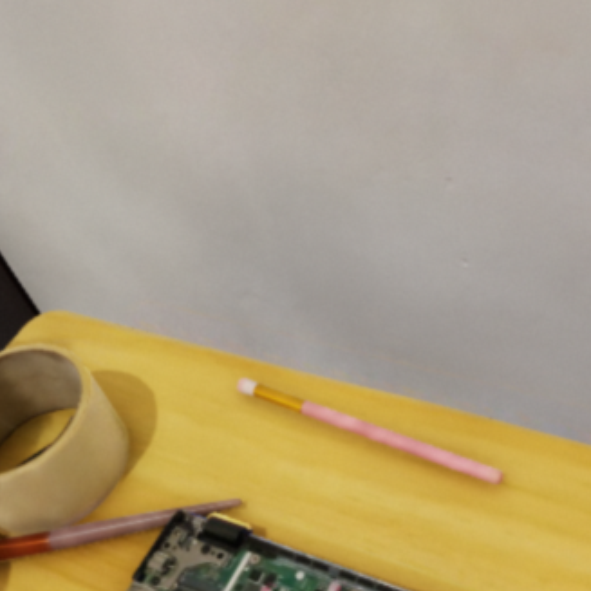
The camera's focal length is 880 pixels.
How far away from the viewer does the beige tape roll at pixel [102, 441] sit? I need it in mm. Digits only.
440
What's farther from the viewpoint: the point at [432, 445] or the point at [55, 407]?
point at [55, 407]
Measure how far the point at [356, 449] and the point at [432, 445] are from each other. I need it in mm. Digits only.
38
